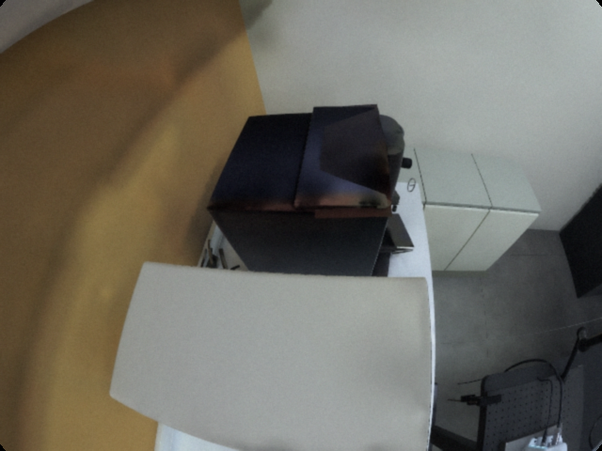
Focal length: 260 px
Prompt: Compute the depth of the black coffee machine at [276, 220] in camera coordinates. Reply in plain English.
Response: Maybe 0.406 m.

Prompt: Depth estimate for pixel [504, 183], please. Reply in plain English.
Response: That's 0.961 m.

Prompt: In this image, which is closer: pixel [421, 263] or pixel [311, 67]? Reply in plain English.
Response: That's pixel [421, 263].

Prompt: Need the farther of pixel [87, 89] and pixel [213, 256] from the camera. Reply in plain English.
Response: Pixel [213, 256] is the farther one.

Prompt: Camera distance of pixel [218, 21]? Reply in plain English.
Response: Pixel [218, 21] sits about 0.595 m away.

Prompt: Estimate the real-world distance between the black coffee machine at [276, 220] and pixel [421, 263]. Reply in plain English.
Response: Roughly 0.441 m.

